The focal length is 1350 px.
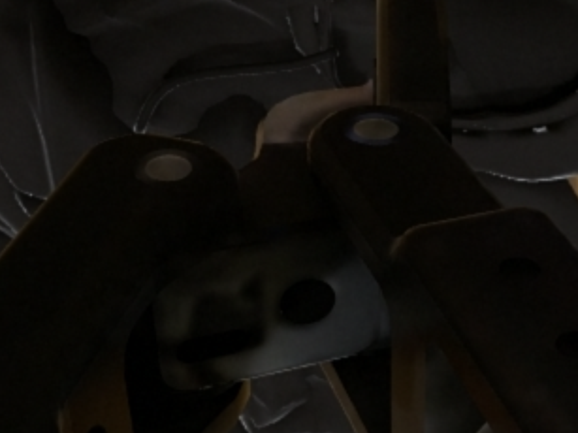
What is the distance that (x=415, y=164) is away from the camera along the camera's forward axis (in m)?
0.117

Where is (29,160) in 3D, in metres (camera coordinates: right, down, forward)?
(-0.124, -0.027, 0.658)

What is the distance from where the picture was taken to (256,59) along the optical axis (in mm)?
618

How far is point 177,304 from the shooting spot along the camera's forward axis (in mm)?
119

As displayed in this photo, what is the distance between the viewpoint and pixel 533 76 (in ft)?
1.971

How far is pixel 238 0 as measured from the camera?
590 mm

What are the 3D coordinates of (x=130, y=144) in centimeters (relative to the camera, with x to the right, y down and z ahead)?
(-1.4, -0.7, 12.2)

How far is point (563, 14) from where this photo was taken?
58.3cm

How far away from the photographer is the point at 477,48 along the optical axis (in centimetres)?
60.2

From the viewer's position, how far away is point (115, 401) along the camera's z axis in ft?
0.348

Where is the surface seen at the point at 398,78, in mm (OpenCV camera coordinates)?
(11, -14, 135)

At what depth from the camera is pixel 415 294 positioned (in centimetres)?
10.0
